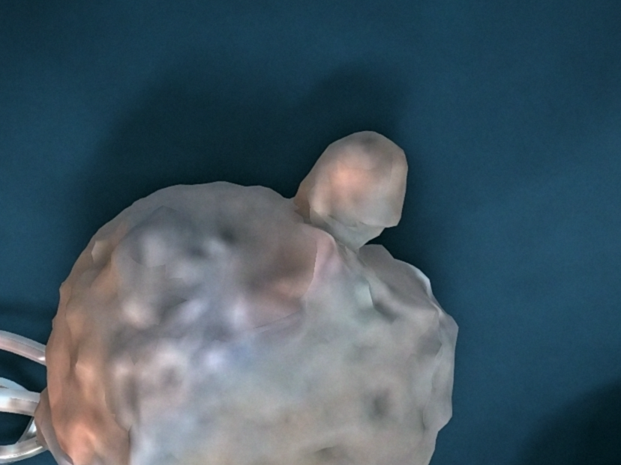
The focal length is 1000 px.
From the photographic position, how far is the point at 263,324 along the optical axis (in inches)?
5.35

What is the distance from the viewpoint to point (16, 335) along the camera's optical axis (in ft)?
0.587

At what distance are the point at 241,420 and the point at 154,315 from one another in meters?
0.019

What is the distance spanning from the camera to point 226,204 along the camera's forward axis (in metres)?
0.146

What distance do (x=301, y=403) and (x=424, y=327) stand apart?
25mm

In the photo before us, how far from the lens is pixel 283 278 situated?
0.457 feet

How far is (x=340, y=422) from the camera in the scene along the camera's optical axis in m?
0.143

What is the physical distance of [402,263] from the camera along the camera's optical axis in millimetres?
166

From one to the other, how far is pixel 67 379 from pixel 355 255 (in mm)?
47

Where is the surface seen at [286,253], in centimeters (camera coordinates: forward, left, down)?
(14.2, 0.3, 0.3)

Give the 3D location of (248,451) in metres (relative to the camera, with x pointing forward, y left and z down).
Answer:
(0.140, 0.009, 0.031)

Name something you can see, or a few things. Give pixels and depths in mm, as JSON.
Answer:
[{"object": "plush keychain", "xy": [181, 346], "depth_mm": 133}]

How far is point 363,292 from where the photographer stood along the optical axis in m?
0.147

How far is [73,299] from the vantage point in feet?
0.477
